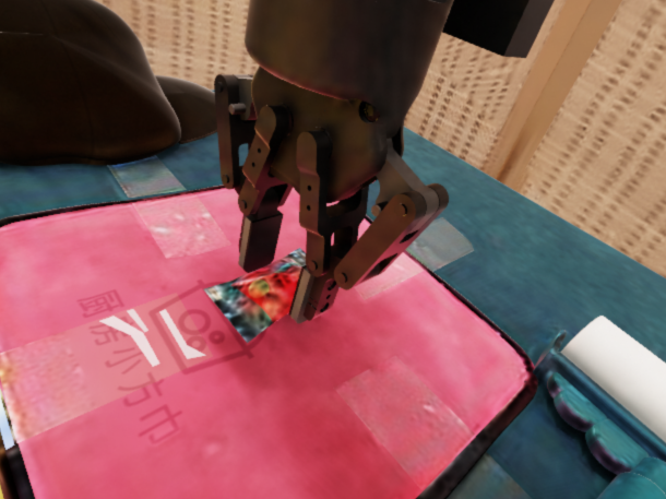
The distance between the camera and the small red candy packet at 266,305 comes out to 9.1 inches.
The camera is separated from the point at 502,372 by 11.4 inches.
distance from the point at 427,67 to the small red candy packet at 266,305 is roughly 5.5 inches
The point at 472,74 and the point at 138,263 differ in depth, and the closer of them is the point at 138,263.
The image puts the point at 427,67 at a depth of 6.5 inches.
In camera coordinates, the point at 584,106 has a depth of 21.6 inches.
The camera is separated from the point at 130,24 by 23.4 inches.
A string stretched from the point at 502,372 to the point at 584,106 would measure 16.7 inches.
